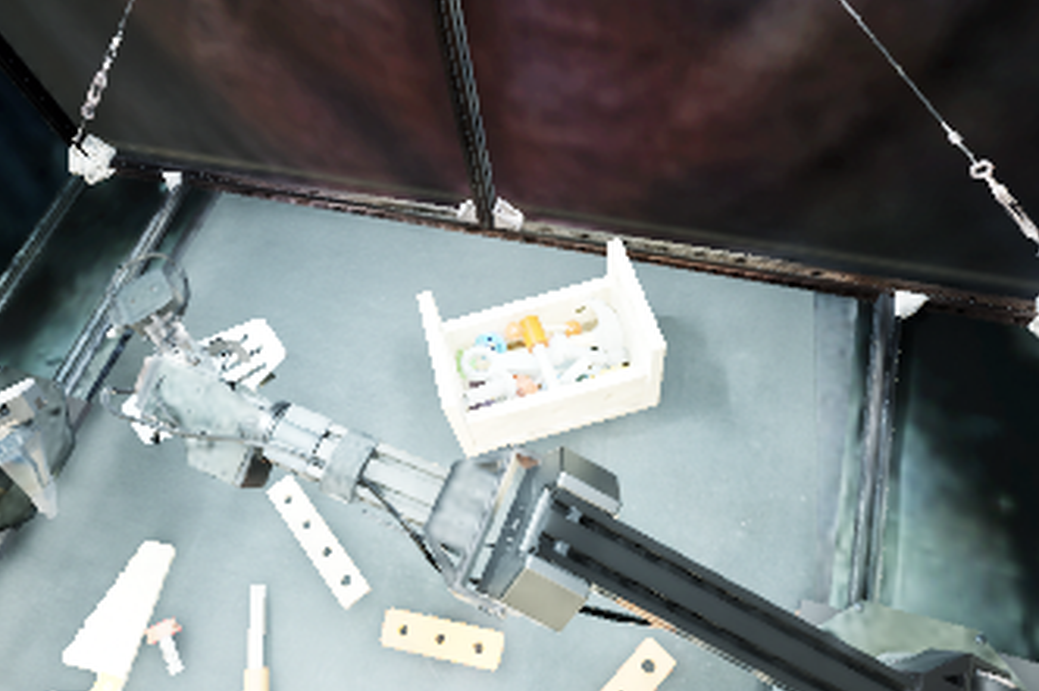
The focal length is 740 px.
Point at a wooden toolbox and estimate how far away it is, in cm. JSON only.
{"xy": [530, 420], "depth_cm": 72.8}
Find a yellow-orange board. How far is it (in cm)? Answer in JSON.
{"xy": [452, 633], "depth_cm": 67.4}
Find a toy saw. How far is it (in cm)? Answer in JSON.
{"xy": [120, 630], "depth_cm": 72.3}
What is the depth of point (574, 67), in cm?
66.5
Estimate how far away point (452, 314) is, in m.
0.851
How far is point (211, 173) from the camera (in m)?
0.998
